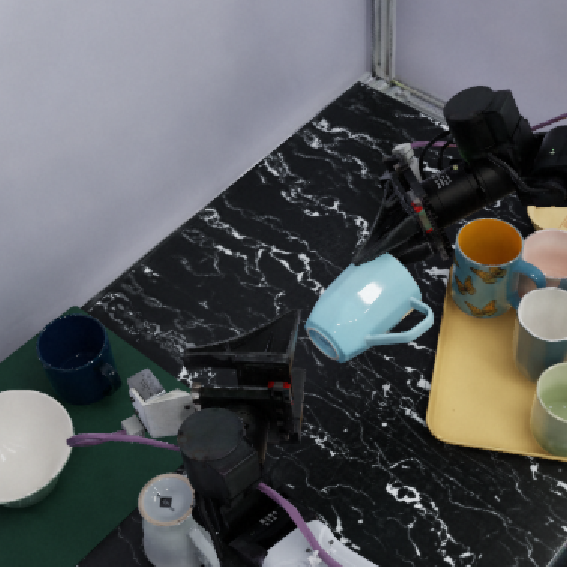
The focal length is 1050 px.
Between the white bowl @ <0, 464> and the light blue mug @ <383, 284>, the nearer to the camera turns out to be the light blue mug.
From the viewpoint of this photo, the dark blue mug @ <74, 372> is 1.29 meters away.
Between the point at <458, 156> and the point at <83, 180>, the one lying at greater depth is the point at <458, 156>.
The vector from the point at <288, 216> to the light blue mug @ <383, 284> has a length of 0.47 meters.
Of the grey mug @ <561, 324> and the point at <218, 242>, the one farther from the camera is the point at <218, 242>.
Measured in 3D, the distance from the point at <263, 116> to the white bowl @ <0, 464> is 0.68 meters.
